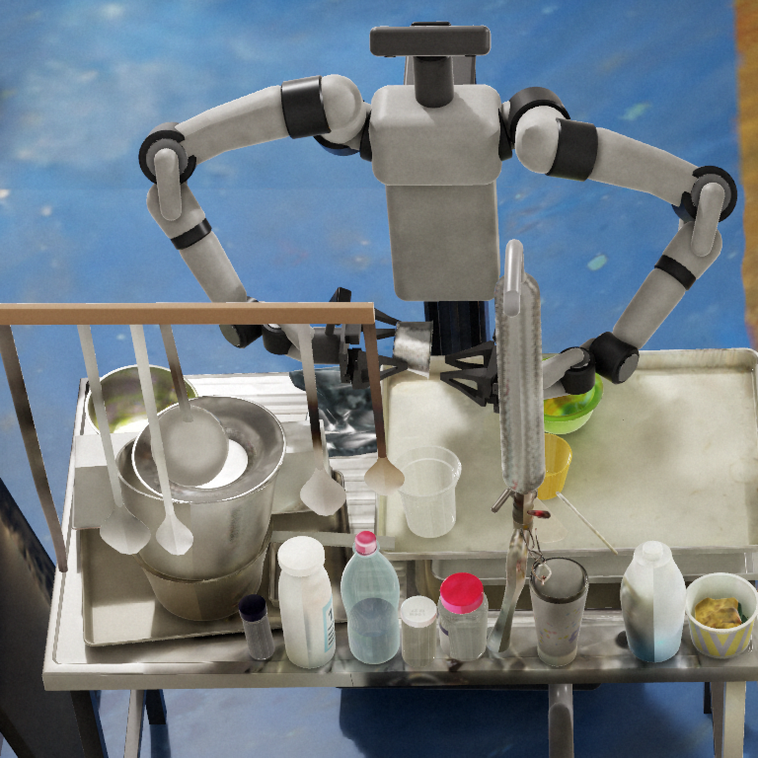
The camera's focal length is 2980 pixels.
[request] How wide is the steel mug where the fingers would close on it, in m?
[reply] 0.06 m.
